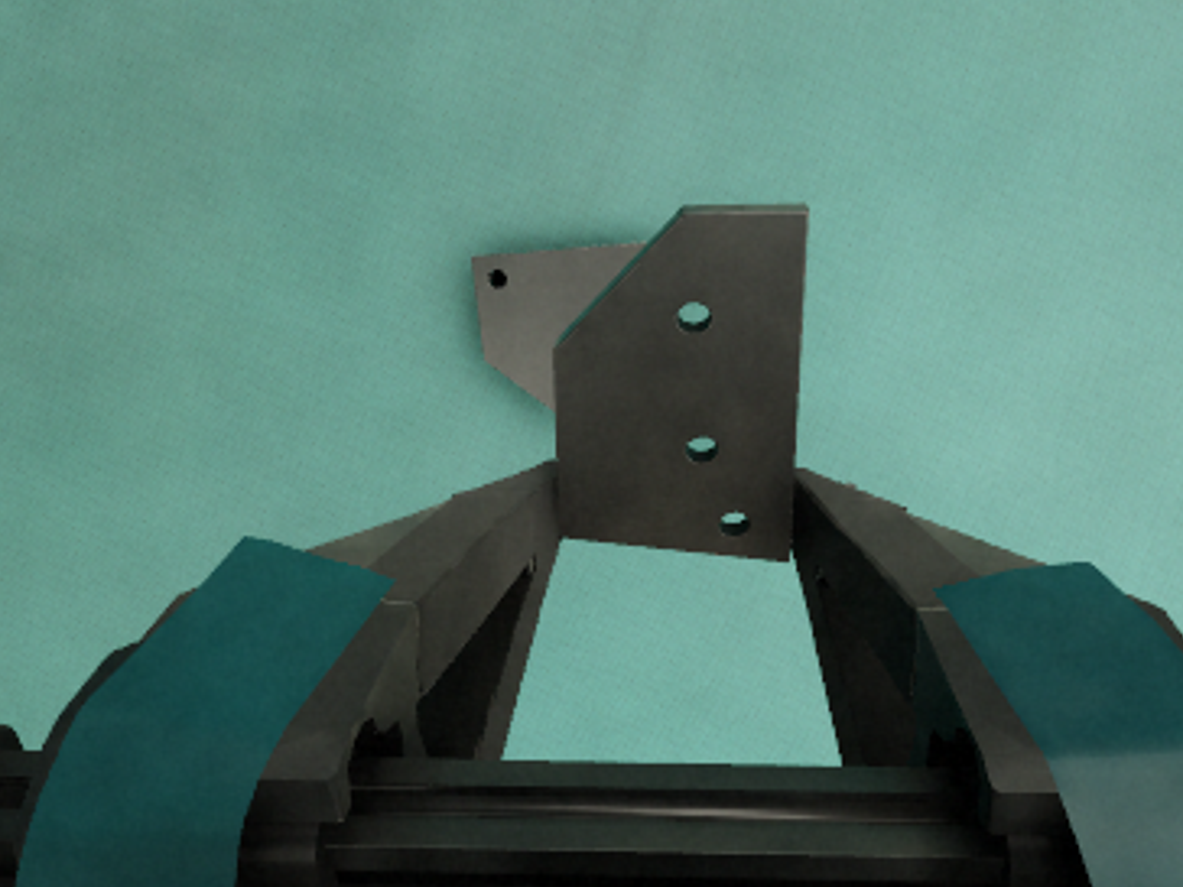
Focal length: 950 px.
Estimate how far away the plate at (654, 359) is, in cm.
14.3
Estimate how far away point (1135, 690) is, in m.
0.084
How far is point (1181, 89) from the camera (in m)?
0.243
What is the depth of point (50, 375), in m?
0.268
